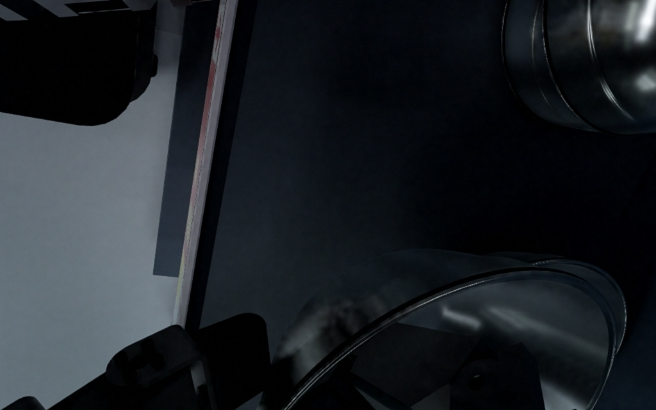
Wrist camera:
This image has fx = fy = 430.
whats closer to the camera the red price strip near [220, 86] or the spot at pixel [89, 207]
the red price strip near [220, 86]
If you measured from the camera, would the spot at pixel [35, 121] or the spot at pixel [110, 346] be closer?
the spot at pixel [35, 121]
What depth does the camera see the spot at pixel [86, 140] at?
108.4 cm
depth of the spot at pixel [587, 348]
17.9 cm
